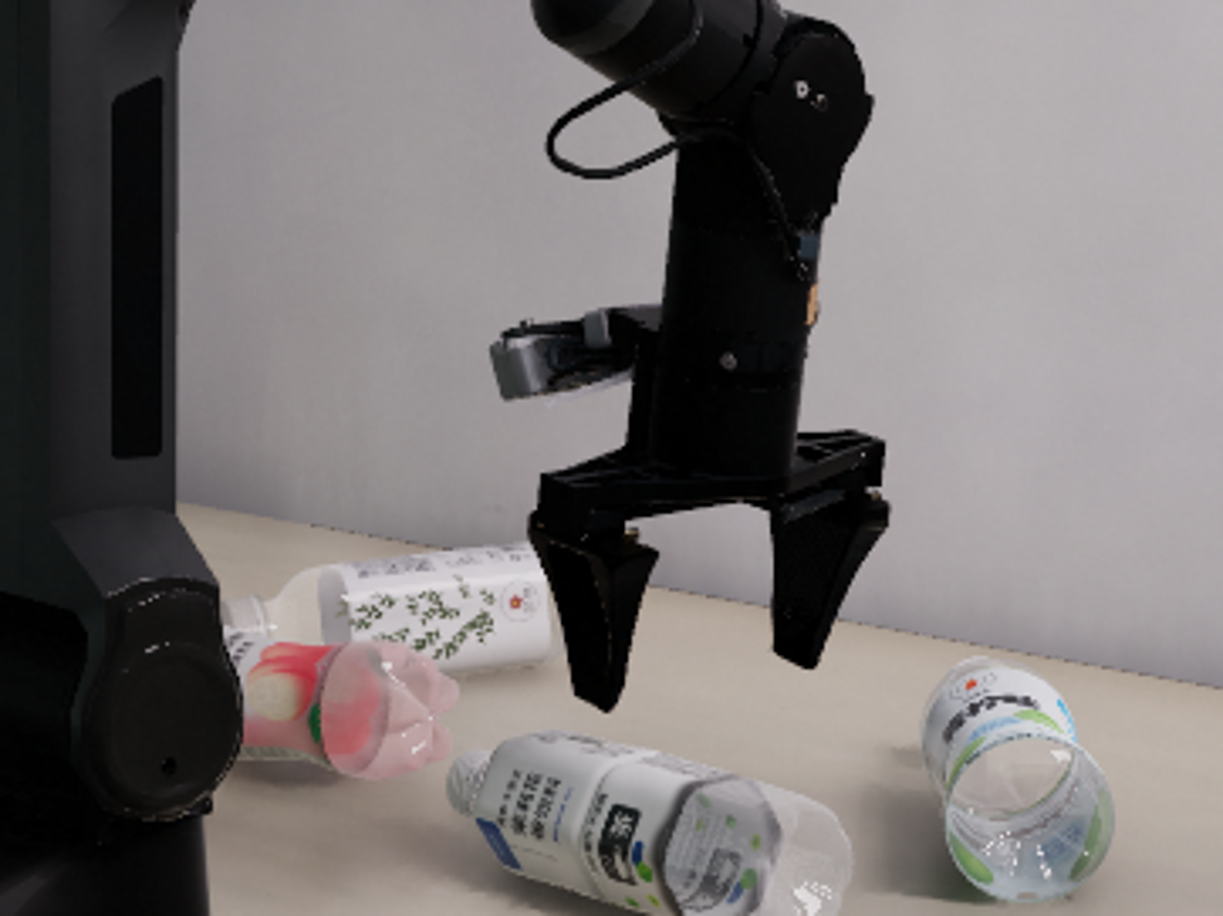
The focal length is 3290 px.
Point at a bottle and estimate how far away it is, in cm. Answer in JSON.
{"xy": [728, 863], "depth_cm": 125.9}
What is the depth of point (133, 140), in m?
1.000
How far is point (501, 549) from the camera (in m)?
1.738
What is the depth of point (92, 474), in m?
1.012
